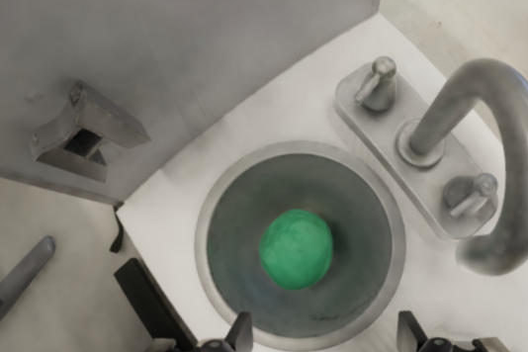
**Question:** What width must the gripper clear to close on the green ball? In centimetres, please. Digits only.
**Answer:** 6.3

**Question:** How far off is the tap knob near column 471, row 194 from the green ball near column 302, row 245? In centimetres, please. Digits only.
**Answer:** 12.8

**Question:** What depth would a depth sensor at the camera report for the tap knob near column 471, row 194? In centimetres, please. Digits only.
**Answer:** 19.5

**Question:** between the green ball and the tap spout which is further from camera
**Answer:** green ball

